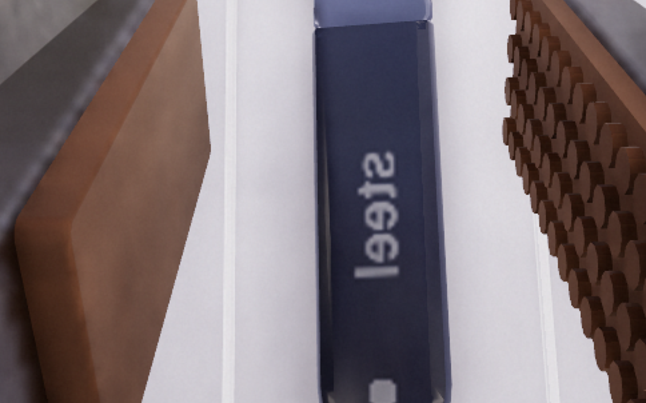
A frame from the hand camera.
between the spot at pixel (351, 79) and the spot at pixel (195, 118) which is further from camera
Answer:
The spot at pixel (351, 79) is deeper.
How far is the spot at pixel (513, 307) to the spot at pixel (330, 62)?
Answer:
Around 4.1 cm.
Let me know the depth of the spot at pixel (299, 264).
Answer:
About 12.4 cm.
